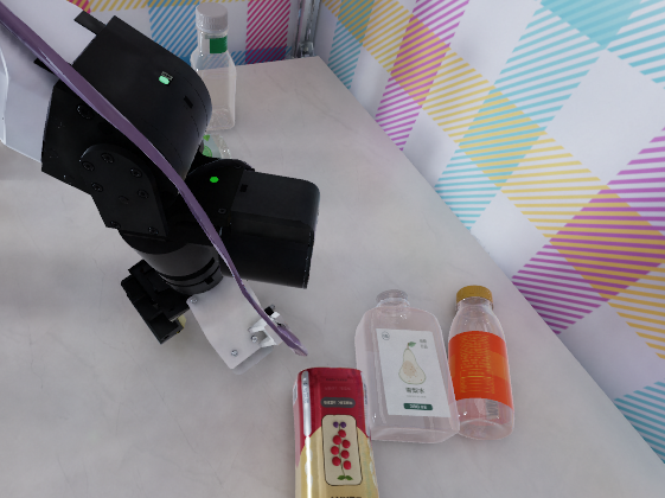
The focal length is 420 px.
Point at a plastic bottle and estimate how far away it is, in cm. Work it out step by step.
Location: (400, 361)
Opposite edges: (389, 297), (418, 442)
Span in pixels = √((418 − 389)² + (442 − 297)²) = 148 px
Actual span ≈ 14.7 cm
Depth = focal length × actual span / span in pixels = 420 × 14.7 / 148 = 41.7 cm
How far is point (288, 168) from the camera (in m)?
0.616
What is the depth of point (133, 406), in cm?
40.4
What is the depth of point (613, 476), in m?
0.423
